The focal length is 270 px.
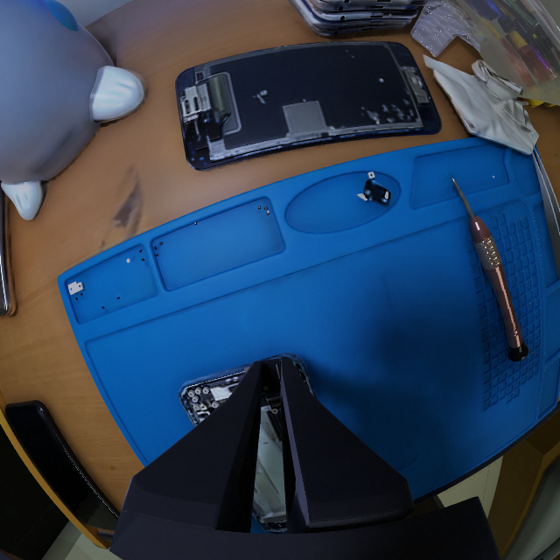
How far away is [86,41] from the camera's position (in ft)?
0.252

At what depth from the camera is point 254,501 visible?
5.29 inches

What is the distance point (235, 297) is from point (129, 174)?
85mm

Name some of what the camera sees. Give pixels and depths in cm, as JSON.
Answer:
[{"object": "detached phone screen", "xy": [244, 115], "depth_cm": 11.2}, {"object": "off-white cloth", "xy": [494, 100], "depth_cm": 10.5}, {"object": "translucent plastic packaging", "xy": [437, 26], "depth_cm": 9.7}, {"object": "pinkish-brown screwdriver", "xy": [519, 349], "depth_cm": 11.5}, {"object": "black smartphone", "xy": [57, 452], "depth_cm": 12.8}, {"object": "small black phone component", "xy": [379, 198], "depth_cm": 11.7}]

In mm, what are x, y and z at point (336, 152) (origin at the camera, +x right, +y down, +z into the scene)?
(27, -61, 119)

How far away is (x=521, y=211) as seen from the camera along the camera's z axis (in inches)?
4.68

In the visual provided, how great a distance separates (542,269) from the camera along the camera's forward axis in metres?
0.122

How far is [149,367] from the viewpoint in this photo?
0.414ft

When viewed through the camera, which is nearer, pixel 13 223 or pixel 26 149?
pixel 26 149

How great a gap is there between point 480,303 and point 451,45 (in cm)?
17.2

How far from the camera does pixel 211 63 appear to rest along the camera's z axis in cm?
10.9

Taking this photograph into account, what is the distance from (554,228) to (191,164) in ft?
0.741

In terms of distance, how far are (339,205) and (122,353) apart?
133 mm

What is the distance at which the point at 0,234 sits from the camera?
0.364ft

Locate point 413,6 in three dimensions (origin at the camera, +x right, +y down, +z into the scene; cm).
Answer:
(7.2, -14.8, 8.2)

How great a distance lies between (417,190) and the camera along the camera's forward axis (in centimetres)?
12.0
